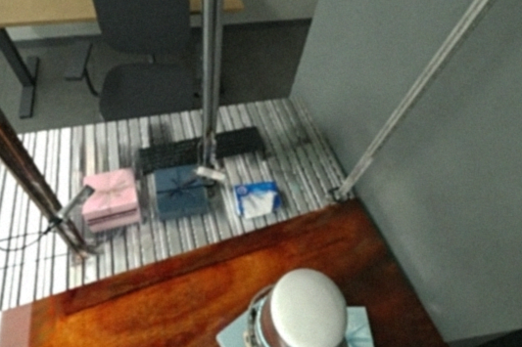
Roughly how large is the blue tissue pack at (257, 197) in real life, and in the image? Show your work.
Physical span ~ 14.2 cm
Opposite edges: (236, 203), (277, 193)
Span in pixels = sqrt((277 - 236)**2 + (203 - 193)**2) = 42 px
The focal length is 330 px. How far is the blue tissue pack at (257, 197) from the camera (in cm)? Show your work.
Depth = focal length * physical span / span in pixels = 330 * 14.2 / 42 = 111.6 cm
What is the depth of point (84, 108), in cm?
224.0
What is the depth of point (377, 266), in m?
1.02
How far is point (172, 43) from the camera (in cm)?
176.0
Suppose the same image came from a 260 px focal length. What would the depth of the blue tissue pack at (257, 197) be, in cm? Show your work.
Depth = focal length * physical span / span in pixels = 260 * 14.2 / 42 = 87.9 cm
